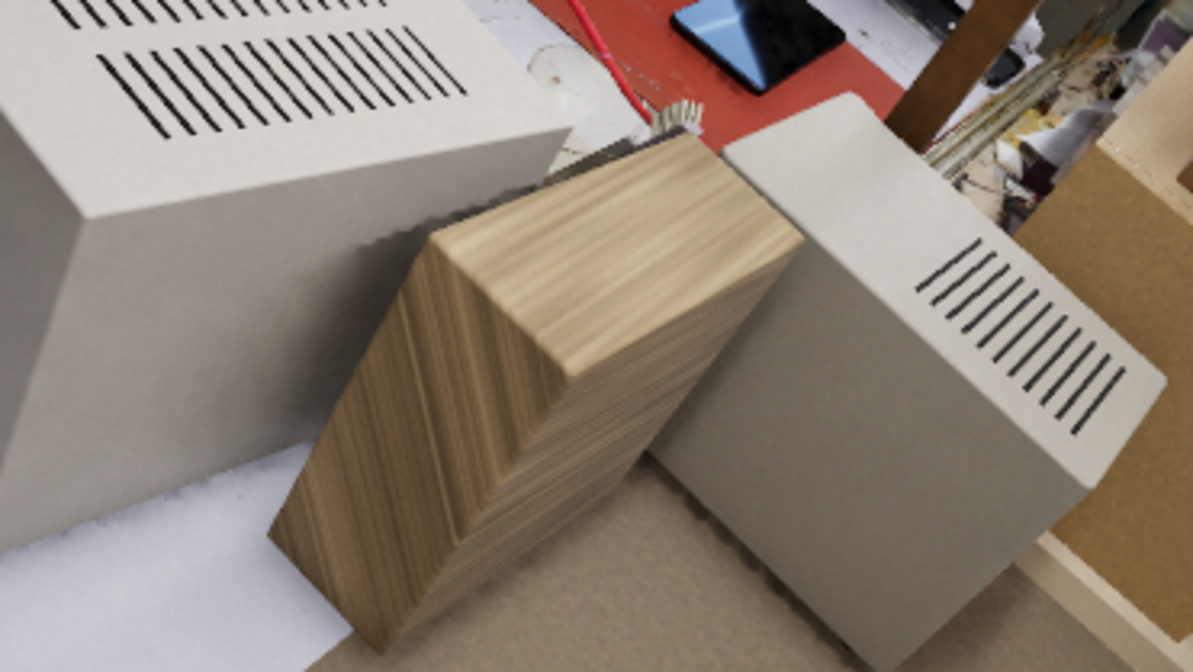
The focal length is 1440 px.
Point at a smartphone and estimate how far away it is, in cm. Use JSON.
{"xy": [747, 49], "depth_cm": 92.8}
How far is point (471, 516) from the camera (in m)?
0.44
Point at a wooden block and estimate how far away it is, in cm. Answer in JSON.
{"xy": [400, 474], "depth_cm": 45.4}
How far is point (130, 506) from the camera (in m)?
0.48
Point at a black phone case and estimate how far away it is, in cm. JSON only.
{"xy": [927, 14], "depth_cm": 116.7}
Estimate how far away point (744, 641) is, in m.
0.59
